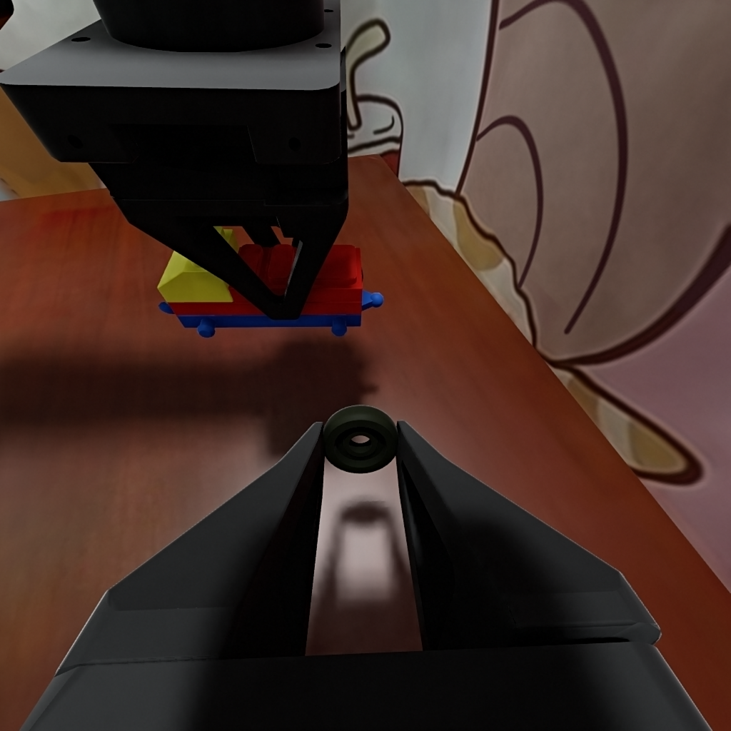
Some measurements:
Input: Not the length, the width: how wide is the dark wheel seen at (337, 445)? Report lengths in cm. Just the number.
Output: 2.7
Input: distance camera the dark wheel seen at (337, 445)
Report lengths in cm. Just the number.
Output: 11.4
